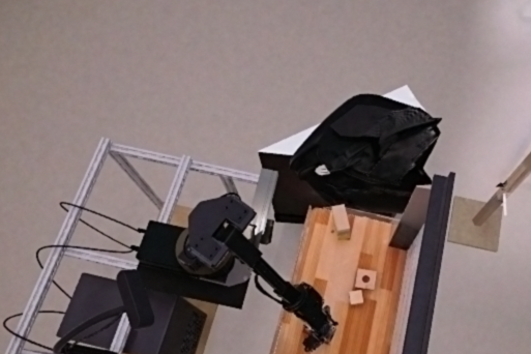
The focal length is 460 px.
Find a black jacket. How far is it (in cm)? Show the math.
Position in the image: (333, 160)
Endpoints: (304, 141), (425, 162)
Size in pixels = sqrt((425 - 304)**2 + (162 - 141)**2) = 123 px
Physical size ~ 31.8 cm
Depth = focal length * physical size / size in pixels = 460 * 31.8 / 123 = 118.9 cm
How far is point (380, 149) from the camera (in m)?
1.164
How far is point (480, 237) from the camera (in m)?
1.668
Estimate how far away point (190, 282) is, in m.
1.023
